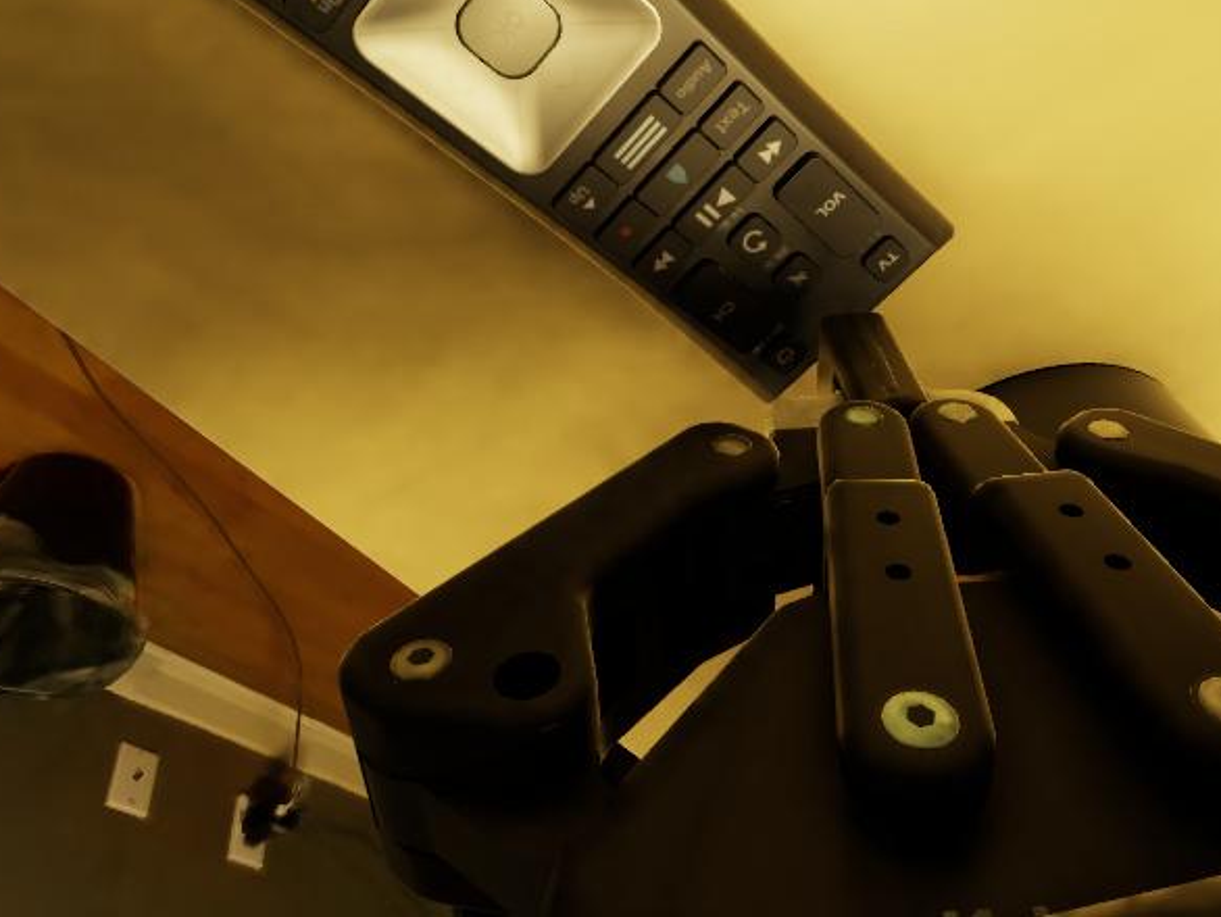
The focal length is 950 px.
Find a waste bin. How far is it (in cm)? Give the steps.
Location: (36, 597)
Opposite edges: (43, 452), (43, 699)
Size in pixels = 699 - 452 = 247 px
True size: about 34.2 cm
Depth = focal length * true size / size in pixels = 950 * 34.2 / 247 = 131.5 cm
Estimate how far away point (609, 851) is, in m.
0.07
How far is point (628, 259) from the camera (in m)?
0.17
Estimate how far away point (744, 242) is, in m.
0.17
